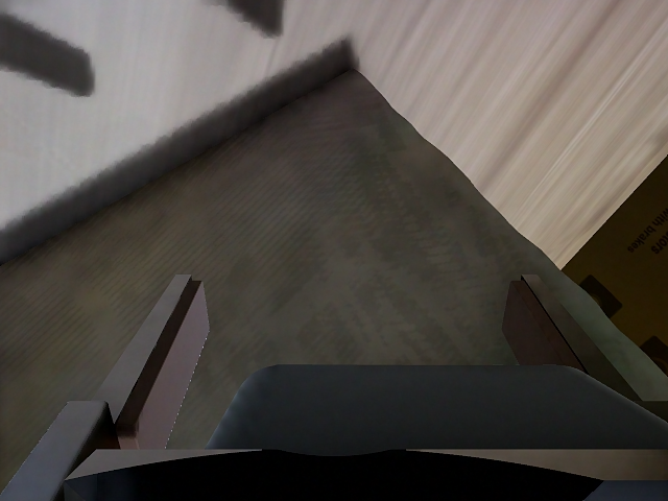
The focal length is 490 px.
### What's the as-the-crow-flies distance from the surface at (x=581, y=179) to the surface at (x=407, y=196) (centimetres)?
about 31.7 centimetres

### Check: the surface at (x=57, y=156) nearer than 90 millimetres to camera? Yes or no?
no

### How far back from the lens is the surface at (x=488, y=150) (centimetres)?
about 32.8 centimetres

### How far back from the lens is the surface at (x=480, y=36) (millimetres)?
about 250 millimetres

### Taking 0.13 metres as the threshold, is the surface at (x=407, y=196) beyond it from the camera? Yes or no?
yes

